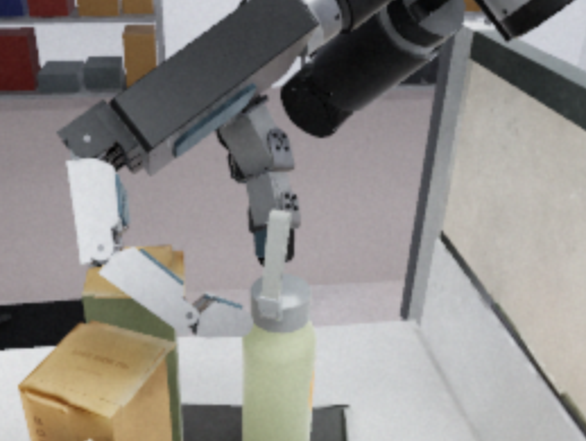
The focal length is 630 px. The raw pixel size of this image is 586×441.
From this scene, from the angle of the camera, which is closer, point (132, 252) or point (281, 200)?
point (132, 252)

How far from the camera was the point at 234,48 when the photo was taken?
338mm

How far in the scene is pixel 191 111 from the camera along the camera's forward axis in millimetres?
331

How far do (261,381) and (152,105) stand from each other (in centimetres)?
24.0

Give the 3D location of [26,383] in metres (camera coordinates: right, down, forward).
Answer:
(-0.153, 0.093, 0.345)

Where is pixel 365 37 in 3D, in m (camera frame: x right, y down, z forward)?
(0.058, -0.149, 0.519)

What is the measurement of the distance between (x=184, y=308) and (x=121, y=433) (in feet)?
0.270

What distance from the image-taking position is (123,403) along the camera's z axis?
335 millimetres

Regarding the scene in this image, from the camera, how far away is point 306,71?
64.3 centimetres

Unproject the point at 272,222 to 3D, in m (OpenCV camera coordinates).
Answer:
(-0.015, 0.002, 0.421)

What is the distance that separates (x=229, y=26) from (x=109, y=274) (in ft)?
0.486

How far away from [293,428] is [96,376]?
0.199m

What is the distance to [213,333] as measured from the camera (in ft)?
1.091

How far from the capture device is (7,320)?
4.126 feet

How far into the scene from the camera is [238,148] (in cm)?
46.4

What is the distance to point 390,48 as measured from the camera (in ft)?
1.664

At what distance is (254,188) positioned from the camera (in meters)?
0.462

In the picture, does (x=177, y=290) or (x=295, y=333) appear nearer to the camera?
(x=177, y=290)

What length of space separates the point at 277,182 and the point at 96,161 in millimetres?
160

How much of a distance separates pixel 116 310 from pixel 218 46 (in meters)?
0.202
